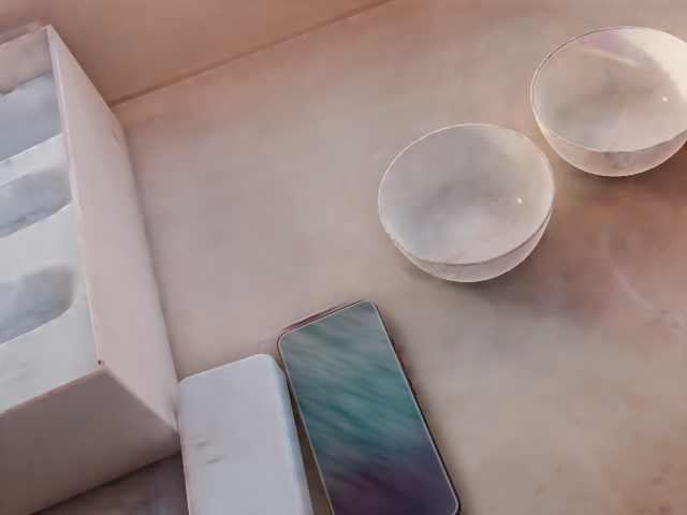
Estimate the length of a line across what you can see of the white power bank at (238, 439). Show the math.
Actual span ≈ 7.5 cm
Edges: (181, 446), (297, 433)
Span in pixels = √((297 - 181)² + (446 - 433)²) = 117 px
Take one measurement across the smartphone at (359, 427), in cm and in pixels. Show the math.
Actual span ≈ 7.6 cm
Edges: (309, 449), (419, 403)
Span in pixels = √((419 - 309)² + (449 - 403)²) = 119 px
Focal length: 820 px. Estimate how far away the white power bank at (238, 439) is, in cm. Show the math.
Distance = focal length · actual span / span in pixels = 820 · 7.5 / 117 = 52.6 cm
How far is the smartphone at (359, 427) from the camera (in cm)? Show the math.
Distance = focal length · actual span / span in pixels = 820 · 7.6 / 119 = 52.4 cm
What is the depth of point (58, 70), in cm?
61.4
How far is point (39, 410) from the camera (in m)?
0.46
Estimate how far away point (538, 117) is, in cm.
56.6
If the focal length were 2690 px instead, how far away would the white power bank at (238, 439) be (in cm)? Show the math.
Distance = focal length · actual span / span in pixels = 2690 · 7.5 / 117 = 172.4 cm
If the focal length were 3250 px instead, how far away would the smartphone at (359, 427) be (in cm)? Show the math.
Distance = focal length · actual span / span in pixels = 3250 · 7.6 / 119 = 207.6 cm
